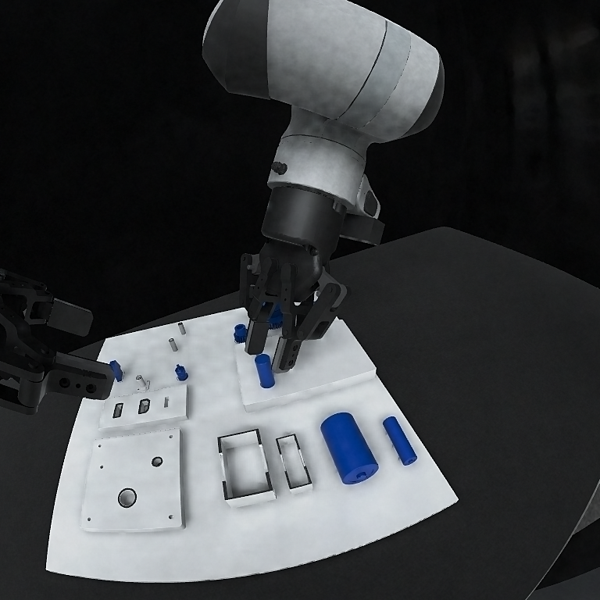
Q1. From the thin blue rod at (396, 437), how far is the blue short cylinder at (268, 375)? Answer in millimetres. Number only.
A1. 143

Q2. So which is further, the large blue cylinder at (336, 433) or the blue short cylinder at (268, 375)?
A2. blue short cylinder

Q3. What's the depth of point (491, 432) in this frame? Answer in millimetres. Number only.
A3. 242

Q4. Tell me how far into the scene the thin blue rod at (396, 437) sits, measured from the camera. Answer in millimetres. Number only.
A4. 241

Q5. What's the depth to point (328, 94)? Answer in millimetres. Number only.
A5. 164

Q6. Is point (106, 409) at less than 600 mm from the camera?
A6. yes

